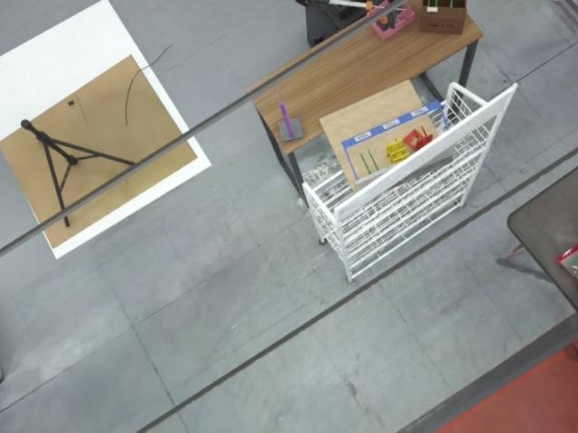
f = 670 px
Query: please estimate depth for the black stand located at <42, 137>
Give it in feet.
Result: approx. 11.3 ft
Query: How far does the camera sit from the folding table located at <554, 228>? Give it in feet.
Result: approx. 8.9 ft
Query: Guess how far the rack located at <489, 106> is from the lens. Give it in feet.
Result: approx. 7.0 ft
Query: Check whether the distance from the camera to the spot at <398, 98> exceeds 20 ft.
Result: no
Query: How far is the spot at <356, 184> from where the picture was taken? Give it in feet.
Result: approx. 8.0 ft
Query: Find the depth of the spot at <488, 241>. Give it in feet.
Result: approx. 11.3 ft
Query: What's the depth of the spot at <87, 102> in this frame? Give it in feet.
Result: approx. 12.9 ft
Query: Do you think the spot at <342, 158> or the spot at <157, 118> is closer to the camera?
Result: the spot at <342, 158>
